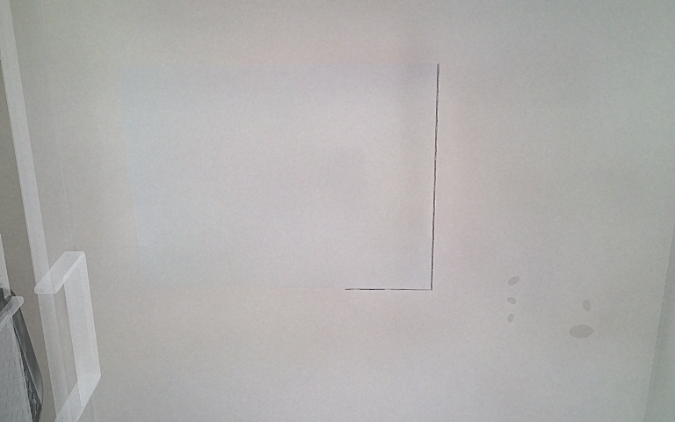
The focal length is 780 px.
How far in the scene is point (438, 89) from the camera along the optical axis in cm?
7.5
